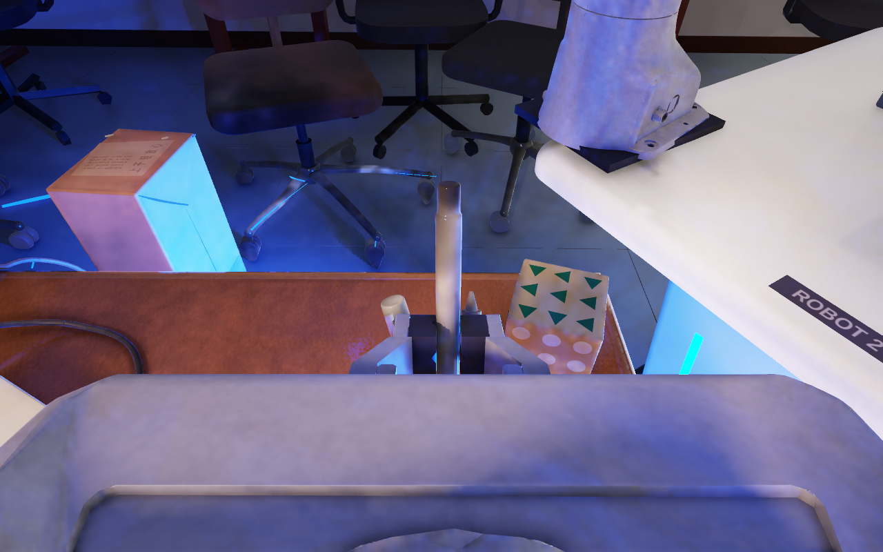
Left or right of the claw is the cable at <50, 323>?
For alignment with the cable at <50, 323>, the direction of travel is left.
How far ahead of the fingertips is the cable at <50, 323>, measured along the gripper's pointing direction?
Counting only the direction the gripper points, the cable at <50, 323> is ahead of the jaw tips by 0.144 m.
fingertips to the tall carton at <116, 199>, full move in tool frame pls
The hand-frame displacement from the fingertips to the tall carton at <116, 199> is 0.292 m to the left, 0.034 m down and 0.267 m forward.
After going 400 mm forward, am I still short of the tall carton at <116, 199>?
No.
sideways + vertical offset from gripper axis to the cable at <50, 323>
The in-plane displacement from the gripper axis to the cable at <50, 323> amounts to 0.282 m to the left and 0.087 m down.
